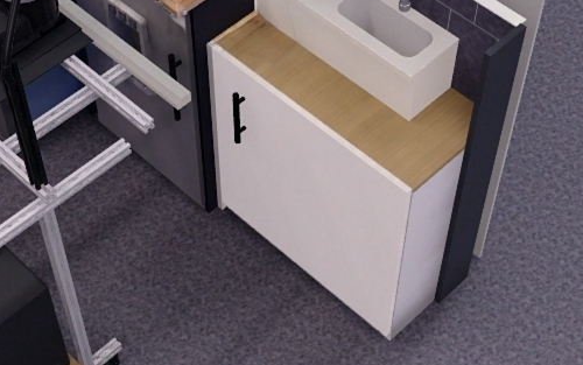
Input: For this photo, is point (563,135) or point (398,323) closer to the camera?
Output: point (398,323)
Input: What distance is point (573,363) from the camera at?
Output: 222 cm
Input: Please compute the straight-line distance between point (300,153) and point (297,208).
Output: 16 cm
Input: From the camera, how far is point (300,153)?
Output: 204 cm
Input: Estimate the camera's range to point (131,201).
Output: 244 cm
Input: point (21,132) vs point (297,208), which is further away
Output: point (297,208)
